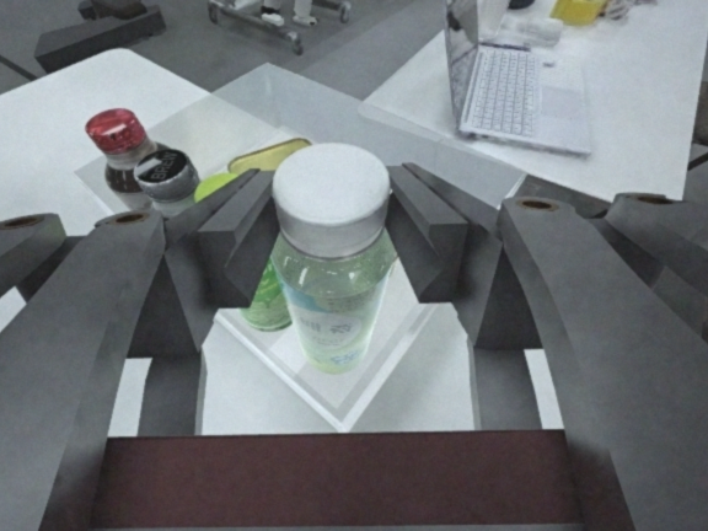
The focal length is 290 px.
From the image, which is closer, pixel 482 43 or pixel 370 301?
pixel 370 301

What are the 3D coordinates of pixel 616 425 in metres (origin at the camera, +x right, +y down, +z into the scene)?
(0.014, 0.008, 0.017)

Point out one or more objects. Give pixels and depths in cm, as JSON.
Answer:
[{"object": "laptop", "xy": [540, 96], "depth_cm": 66.7}, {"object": "white capped green bottle", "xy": [336, 315], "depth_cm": 12.7}]

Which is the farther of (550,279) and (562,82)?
(562,82)

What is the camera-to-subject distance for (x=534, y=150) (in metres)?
0.59

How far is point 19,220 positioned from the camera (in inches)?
1.75

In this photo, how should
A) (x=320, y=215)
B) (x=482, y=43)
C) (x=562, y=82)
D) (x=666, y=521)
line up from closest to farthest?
(x=666, y=521) → (x=320, y=215) → (x=562, y=82) → (x=482, y=43)

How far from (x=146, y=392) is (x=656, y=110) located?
96.7 cm

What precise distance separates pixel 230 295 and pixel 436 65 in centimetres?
88.5

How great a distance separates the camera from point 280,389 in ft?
0.81

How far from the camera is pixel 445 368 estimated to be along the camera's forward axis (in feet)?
0.87

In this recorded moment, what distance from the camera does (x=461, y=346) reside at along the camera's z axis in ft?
0.91

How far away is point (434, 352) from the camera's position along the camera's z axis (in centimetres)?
27.3

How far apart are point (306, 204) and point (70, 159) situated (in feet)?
1.67

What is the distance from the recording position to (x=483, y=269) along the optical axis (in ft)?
0.18

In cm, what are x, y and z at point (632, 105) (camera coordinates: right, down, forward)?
(57.7, -33.8, 68.1)

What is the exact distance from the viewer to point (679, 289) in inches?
49.32

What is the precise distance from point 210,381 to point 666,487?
0.941 feet
